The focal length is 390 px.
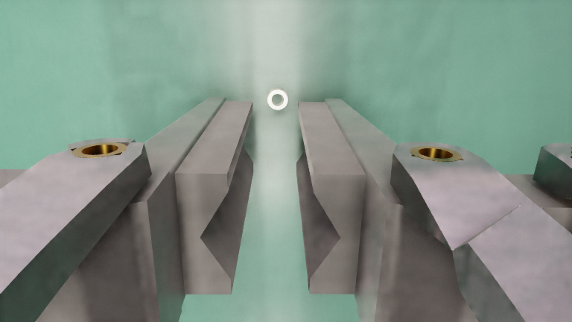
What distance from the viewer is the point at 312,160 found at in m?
0.062

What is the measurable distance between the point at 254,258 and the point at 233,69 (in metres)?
0.063

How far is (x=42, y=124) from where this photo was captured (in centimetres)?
11.5

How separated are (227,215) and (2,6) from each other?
3.44 inches

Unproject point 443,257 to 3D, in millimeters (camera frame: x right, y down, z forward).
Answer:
(19, 12, 46)

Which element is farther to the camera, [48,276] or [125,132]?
[125,132]

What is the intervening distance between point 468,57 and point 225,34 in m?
0.069

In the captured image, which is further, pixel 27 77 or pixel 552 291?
pixel 27 77

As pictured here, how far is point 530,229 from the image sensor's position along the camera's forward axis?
30 mm

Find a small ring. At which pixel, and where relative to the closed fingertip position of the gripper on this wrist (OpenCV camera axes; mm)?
(270, 104), offset (-1, -10, 1)

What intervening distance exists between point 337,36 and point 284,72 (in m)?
0.018

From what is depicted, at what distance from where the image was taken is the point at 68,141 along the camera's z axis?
0.382ft

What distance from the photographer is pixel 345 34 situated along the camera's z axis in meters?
0.107

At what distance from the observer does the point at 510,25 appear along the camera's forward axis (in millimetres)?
107

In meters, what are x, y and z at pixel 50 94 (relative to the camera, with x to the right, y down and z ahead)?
(-0.068, -0.019, 0.111)

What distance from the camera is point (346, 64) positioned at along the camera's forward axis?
4.32 inches

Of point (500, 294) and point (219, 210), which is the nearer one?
point (500, 294)

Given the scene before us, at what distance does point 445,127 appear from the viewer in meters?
0.117
